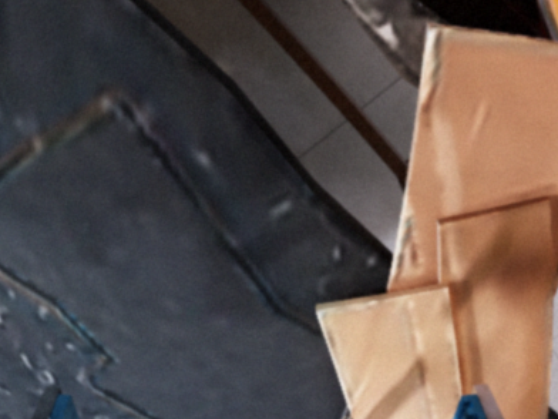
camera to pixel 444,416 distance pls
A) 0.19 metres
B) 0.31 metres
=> A)
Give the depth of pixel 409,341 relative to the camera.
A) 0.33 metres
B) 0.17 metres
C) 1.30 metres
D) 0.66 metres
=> B)
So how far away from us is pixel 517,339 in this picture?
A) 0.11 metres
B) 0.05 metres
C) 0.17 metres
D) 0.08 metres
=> C)
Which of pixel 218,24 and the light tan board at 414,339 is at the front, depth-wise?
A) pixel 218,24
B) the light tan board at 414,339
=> B)
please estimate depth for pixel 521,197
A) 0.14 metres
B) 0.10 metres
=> A)
